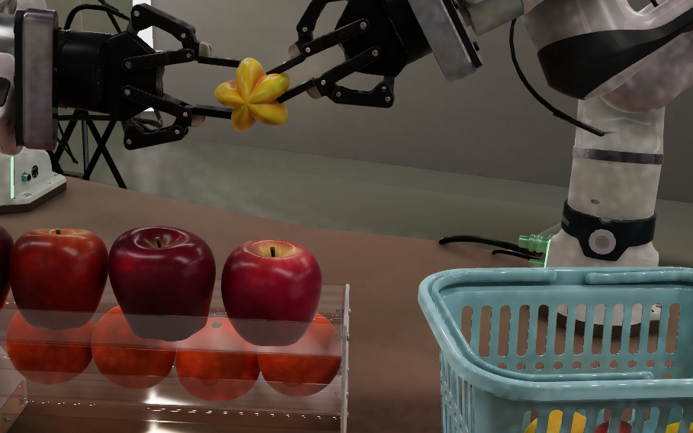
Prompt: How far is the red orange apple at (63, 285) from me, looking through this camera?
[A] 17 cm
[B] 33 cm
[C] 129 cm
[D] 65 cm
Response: [D] 65 cm

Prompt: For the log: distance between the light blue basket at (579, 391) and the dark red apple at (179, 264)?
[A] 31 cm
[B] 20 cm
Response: [A] 31 cm

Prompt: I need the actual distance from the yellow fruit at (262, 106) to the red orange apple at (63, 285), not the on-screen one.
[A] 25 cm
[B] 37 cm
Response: [A] 25 cm

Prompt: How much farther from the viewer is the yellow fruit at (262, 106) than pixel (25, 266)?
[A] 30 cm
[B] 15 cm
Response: [B] 15 cm

